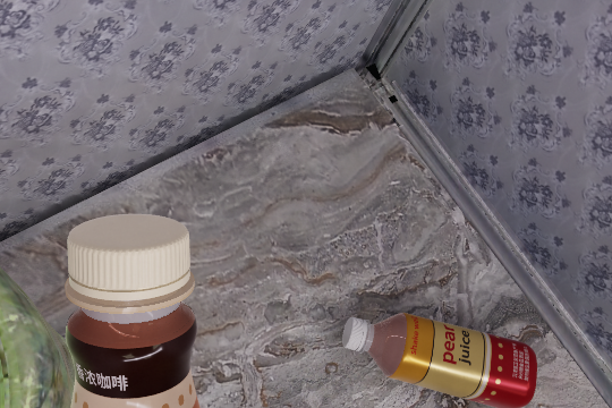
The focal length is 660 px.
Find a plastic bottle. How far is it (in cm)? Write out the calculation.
Pixel: (457, 370)
Edges: (364, 338), (537, 381)
Apparent span = √((537 - 364)² + (381 - 338)²) = 178 px
Real span ≈ 16.5 cm
Depth = focal length · real span / apparent span = 660 · 16.5 / 178 = 61.2 cm
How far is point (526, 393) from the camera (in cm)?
62.1
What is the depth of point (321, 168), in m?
0.74
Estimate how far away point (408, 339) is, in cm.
61.7
